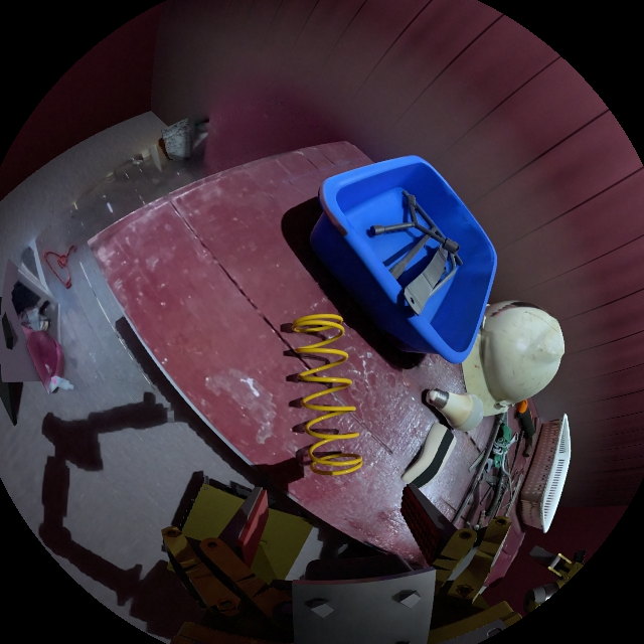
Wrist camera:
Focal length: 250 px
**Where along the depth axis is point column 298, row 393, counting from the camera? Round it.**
around 25 cm

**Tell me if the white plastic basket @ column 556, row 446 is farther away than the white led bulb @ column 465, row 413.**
yes

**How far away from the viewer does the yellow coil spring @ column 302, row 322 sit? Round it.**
around 22 cm

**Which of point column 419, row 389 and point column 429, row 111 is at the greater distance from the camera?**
point column 429, row 111

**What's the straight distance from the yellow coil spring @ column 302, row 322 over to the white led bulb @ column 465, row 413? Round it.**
around 26 cm

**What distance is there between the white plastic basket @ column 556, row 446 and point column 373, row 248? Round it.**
around 72 cm

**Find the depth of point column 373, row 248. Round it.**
around 35 cm

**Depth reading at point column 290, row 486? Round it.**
around 21 cm

